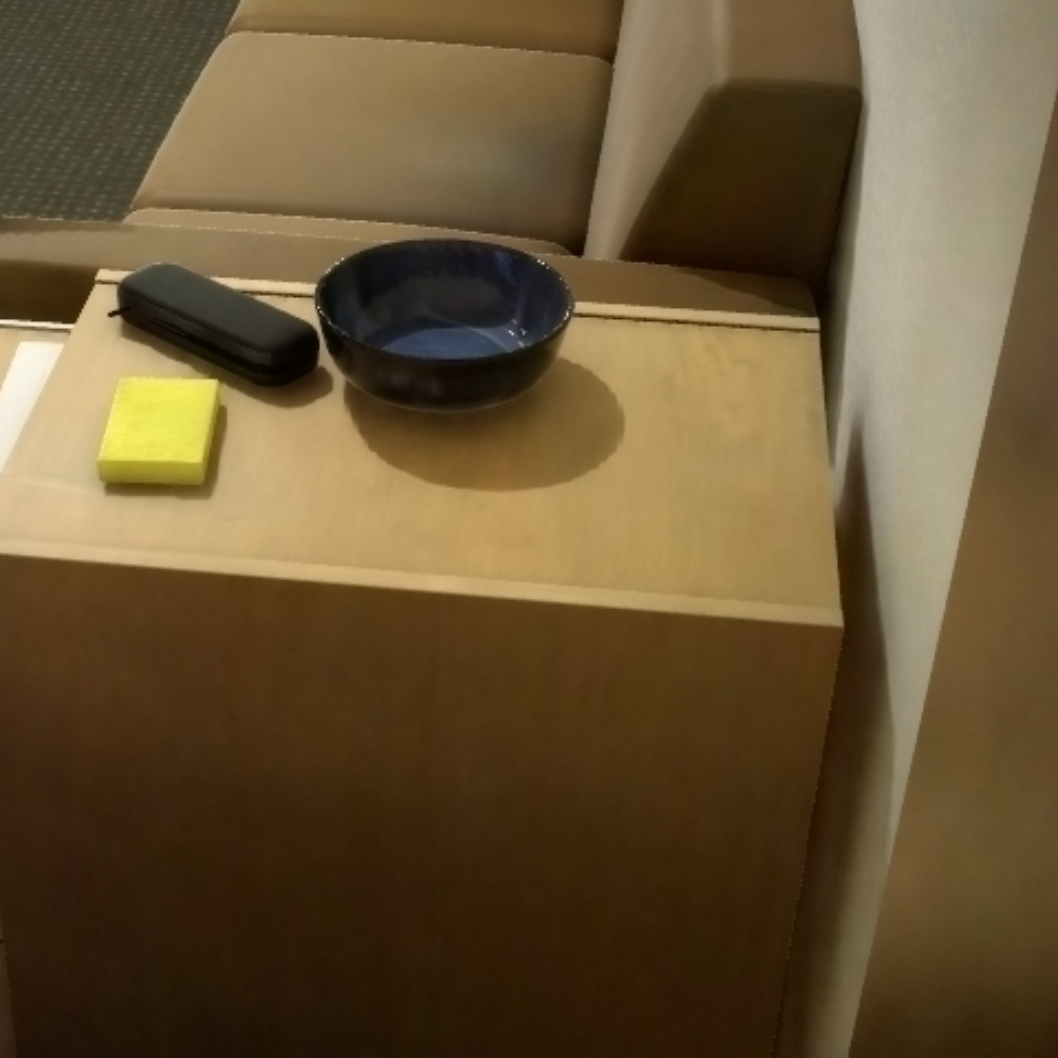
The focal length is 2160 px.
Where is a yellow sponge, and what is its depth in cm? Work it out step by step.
Position in the image: (150, 446)
Edge pixels: (106, 429), (213, 432)
Size in the image = √((213 − 106)² + (432 − 429)²) = 107 px
Actual size ≈ 7.4 cm
Distance from the camera = focal length × actual size / size in the image = 2160 × 7.4 / 107 = 149.4 cm
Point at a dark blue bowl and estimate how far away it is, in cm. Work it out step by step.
Position in the image: (466, 353)
Edge pixels: (320, 325), (568, 325)
Size in the image = 568 − 320 = 248 px
Actual size ≈ 17.3 cm
Distance from the camera = focal length × actual size / size in the image = 2160 × 17.3 / 248 = 150.7 cm
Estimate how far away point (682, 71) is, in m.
1.907
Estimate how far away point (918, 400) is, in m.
1.334
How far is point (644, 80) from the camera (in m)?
2.145
